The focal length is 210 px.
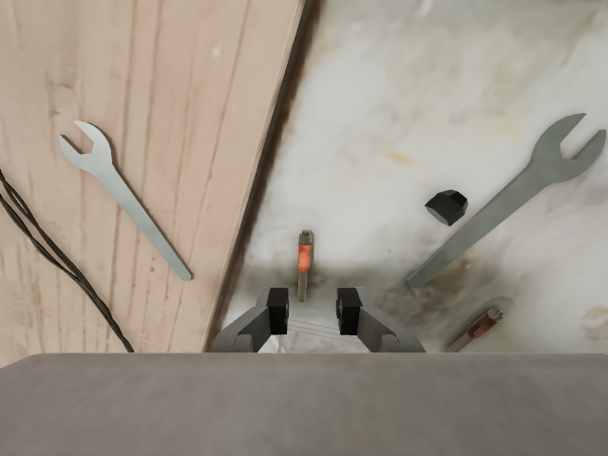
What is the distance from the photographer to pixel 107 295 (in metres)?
0.146

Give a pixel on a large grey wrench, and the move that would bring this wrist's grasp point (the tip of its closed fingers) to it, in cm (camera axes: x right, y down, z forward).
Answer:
[544,156], offset (14.3, -8.3, 1.1)

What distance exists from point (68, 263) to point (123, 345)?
74mm

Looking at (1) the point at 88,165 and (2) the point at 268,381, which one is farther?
(1) the point at 88,165

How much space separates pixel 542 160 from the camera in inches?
5.15

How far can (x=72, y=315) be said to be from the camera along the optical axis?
151 millimetres

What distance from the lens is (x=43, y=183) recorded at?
0.118m

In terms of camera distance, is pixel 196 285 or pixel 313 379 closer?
pixel 313 379

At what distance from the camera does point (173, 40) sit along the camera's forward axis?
0.316 ft

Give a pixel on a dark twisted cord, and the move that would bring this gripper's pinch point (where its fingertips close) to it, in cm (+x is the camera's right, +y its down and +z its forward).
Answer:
[129, 348], offset (-13.4, 5.1, 3.7)

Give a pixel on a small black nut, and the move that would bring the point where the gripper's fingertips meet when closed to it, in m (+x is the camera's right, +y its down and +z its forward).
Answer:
(452, 208), offset (0.083, -0.050, 0.006)

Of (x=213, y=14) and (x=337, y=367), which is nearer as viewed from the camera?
(x=337, y=367)

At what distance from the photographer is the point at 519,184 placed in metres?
0.136

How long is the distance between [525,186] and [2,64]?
29.1cm

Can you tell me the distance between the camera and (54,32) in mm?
95

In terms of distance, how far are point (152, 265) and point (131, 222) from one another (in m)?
0.030

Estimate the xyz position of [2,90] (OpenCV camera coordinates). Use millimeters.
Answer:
(-146, -66, 102)

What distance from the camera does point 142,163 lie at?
0.115m

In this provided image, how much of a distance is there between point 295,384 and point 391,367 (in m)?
0.028

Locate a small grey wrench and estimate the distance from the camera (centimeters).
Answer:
(130,202), 12.0 centimeters

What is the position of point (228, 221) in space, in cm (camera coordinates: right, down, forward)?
(-4.6, -0.4, 12.8)
